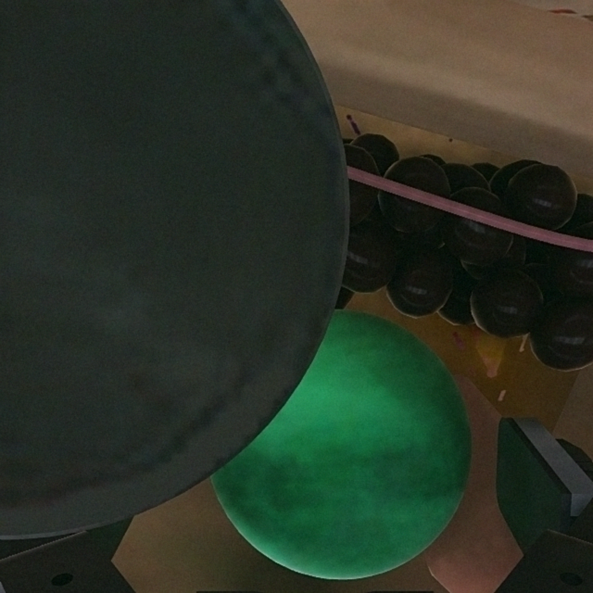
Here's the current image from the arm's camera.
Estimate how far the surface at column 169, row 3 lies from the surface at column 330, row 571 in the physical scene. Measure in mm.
120 millimetres
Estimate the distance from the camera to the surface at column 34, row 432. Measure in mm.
63 millimetres
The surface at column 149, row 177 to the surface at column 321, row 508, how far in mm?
90 millimetres
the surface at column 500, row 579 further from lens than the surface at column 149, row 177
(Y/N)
Y
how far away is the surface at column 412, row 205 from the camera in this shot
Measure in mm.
156 millimetres
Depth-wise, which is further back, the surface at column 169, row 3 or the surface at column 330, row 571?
The surface at column 330, row 571
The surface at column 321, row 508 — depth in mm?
132 millimetres
